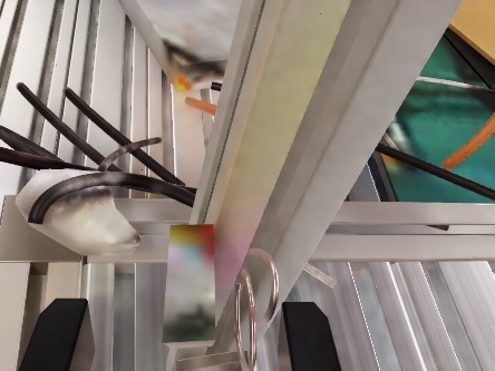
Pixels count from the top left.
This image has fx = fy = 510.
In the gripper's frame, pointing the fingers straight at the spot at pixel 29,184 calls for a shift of 78 mm left and 31 mm down.
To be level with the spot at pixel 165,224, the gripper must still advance 145 mm.
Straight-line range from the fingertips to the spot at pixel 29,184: 152 mm.
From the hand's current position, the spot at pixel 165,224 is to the left.
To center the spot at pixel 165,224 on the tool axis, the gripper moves 18 mm left and 65 mm down.
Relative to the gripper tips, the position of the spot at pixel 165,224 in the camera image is higher.
